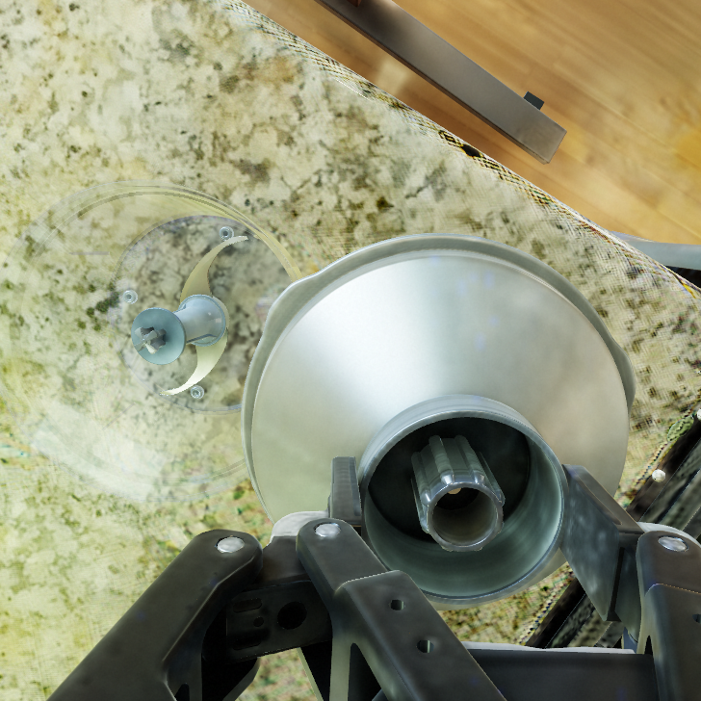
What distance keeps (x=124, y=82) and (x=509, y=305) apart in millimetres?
258

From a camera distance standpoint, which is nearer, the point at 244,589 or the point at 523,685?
the point at 523,685

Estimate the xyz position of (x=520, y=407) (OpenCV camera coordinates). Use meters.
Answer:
(0.046, 0.016, 0.160)

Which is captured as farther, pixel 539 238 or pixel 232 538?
pixel 539 238

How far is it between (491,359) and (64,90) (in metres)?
0.287

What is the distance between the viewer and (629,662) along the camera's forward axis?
3.47 inches

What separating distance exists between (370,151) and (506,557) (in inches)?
9.19

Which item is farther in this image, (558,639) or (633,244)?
(633,244)

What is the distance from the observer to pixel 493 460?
179mm

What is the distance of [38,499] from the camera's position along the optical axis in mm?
372

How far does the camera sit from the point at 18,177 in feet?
1.081

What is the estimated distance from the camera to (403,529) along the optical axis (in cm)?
18.4

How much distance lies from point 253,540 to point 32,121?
0.309 meters

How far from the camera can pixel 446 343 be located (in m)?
0.167

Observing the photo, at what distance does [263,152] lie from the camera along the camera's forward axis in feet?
1.071

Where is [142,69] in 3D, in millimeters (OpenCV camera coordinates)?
(-112, -151, 317)

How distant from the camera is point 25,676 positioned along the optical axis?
15.73 inches

